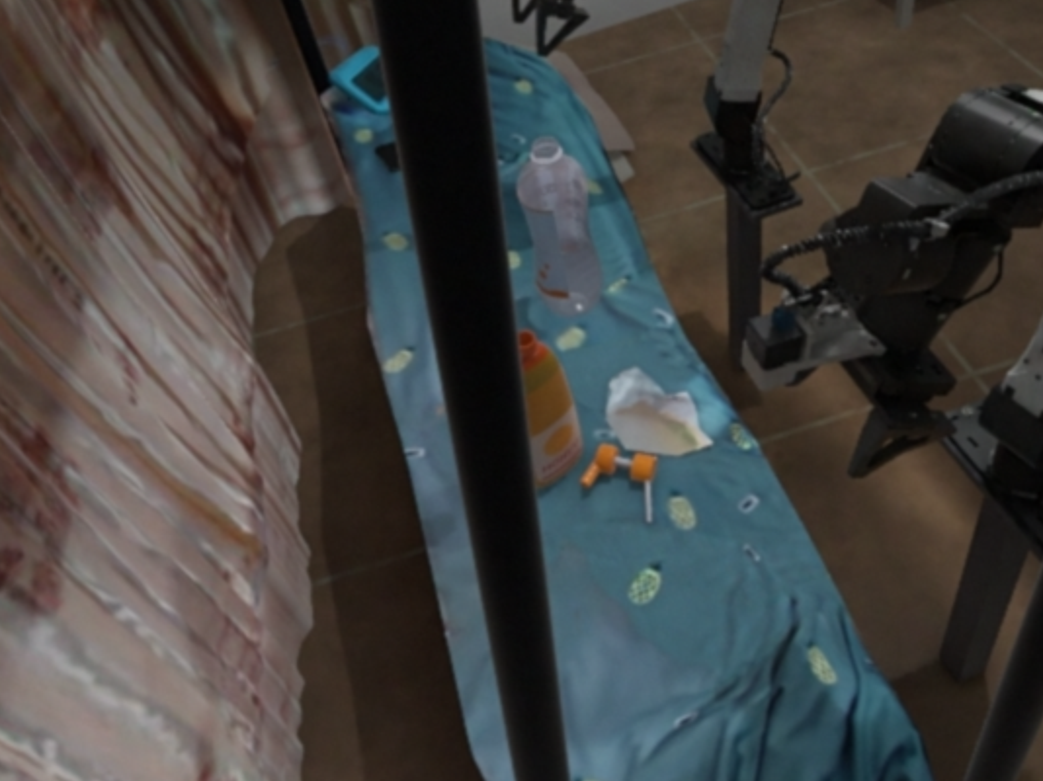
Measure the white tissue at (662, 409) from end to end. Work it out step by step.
Real size: about 10.1 cm
Endpoints: (615, 432), (689, 397)
Size in pixels = sqrt((689 - 615)^2 + (432 - 397)^2) = 82 px
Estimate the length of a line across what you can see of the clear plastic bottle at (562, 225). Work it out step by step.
Real size: about 7.1 cm
Endpoints: (531, 231), (587, 222)
Size in pixels = sqrt((587 - 531)^2 + (231 - 222)^2) = 57 px
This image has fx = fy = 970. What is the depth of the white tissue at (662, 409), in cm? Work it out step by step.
Distance from the camera = focal length * real size / size in pixels = 970 * 10.1 / 82 = 119.5 cm
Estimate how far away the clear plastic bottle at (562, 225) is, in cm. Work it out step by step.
Distance from the camera = focal length * real size / size in pixels = 970 * 7.1 / 57 = 120.8 cm
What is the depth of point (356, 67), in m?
1.795
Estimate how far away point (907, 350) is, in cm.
68.0
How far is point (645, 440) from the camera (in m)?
1.148
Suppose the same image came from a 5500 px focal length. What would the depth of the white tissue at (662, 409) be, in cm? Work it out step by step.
Distance from the camera = focal length * real size / size in pixels = 5500 * 10.1 / 82 = 677.4 cm
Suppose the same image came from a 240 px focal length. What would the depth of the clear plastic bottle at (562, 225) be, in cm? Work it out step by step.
Distance from the camera = focal length * real size / size in pixels = 240 * 7.1 / 57 = 29.9 cm
